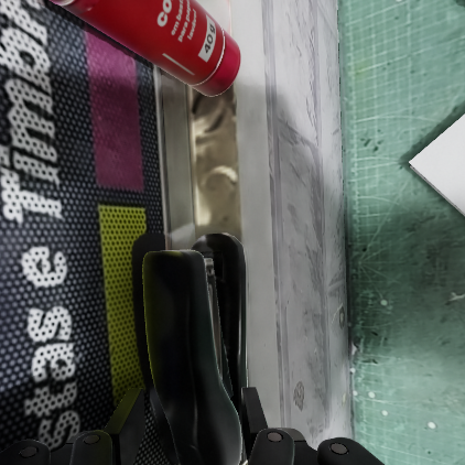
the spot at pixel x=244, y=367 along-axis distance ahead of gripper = 0.02 metres.
